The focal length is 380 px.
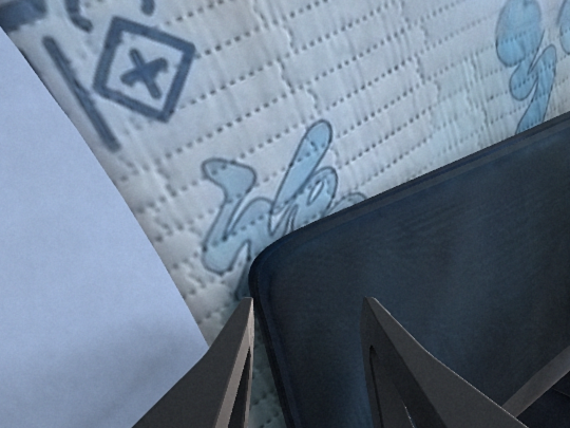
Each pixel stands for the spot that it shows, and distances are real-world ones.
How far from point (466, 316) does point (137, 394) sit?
0.474ft

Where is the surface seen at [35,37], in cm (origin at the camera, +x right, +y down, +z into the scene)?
(-7.1, -5.0, 10.9)

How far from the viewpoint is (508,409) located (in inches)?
8.19

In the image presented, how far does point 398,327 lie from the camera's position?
0.100 m

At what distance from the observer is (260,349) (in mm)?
160

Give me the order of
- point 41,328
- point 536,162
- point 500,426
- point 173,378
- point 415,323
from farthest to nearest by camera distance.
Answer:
point 536,162, point 415,323, point 173,378, point 41,328, point 500,426

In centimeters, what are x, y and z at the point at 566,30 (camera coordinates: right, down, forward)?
(16.2, -10.5, 22.4)

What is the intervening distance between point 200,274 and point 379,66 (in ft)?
0.376

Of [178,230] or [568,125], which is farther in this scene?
[568,125]

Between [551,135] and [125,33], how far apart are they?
200 millimetres

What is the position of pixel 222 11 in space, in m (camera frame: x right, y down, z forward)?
(-0.021, -0.069, 0.132)

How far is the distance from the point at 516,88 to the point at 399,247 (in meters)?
0.124

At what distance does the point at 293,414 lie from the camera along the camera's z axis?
0.523 ft

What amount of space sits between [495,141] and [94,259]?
0.201 meters

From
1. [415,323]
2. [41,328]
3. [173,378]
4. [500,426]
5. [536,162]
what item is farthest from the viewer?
[536,162]

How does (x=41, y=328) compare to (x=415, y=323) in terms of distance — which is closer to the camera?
(x=41, y=328)

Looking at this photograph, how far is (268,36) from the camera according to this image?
141 mm

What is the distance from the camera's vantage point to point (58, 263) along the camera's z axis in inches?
4.60

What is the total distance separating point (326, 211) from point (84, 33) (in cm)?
10.5

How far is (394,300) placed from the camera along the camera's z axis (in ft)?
0.525

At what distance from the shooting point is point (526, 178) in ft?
0.610

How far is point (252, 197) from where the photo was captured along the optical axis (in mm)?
147

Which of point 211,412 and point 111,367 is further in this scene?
point 111,367
